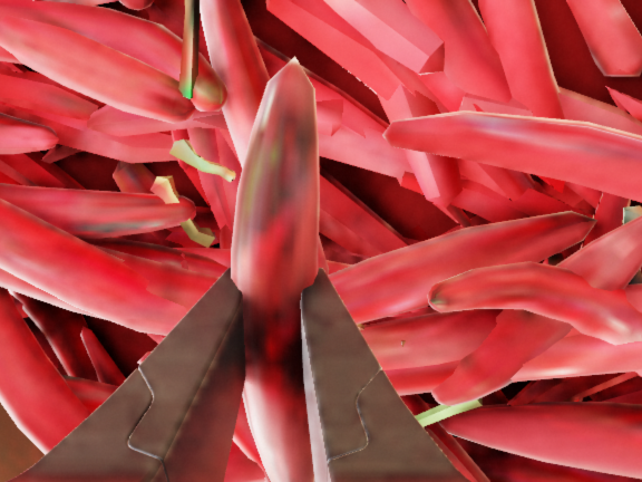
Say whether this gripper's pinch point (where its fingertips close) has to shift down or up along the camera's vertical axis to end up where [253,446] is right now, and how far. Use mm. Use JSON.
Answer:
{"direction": "down", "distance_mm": 52}

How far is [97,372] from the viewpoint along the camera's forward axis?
21.8 centimetres

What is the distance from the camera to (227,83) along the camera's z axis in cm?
15.0

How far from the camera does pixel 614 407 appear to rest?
143mm

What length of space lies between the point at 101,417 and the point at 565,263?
102 millimetres

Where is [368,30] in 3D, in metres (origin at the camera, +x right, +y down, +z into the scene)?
(0.012, -0.053, 0.146)

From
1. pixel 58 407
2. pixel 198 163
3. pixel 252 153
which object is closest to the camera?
pixel 252 153

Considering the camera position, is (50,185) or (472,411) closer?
(472,411)

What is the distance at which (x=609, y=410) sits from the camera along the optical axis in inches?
5.62

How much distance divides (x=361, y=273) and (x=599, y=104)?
0.075 metres

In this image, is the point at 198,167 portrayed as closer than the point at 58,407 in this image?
Yes

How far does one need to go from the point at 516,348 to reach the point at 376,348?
39 millimetres

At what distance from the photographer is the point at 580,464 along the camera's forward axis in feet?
0.475

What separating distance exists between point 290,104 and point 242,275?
0.106ft

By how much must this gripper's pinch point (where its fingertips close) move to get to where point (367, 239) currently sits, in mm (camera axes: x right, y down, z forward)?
(24, -10, 55)

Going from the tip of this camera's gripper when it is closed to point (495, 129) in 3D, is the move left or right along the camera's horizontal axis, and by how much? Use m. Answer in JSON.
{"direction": "right", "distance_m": 0.044}

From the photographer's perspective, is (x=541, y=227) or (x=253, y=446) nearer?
(x=541, y=227)

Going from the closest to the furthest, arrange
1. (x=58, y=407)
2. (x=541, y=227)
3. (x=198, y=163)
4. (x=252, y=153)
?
(x=252, y=153) → (x=541, y=227) → (x=198, y=163) → (x=58, y=407)

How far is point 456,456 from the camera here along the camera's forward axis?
0.168m

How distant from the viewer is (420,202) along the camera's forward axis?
0.177 metres

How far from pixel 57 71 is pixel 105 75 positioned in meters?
0.014

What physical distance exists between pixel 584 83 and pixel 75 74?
0.431ft

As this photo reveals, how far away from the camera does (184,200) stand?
18.0 cm

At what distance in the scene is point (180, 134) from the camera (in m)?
0.183

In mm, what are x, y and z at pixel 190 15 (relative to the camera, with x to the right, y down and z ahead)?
(-30, -52, 135)

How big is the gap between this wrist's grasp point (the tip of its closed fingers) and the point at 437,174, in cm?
5.8

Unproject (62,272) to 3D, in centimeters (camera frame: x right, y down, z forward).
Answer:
(-7.4, 0.9, 16.9)
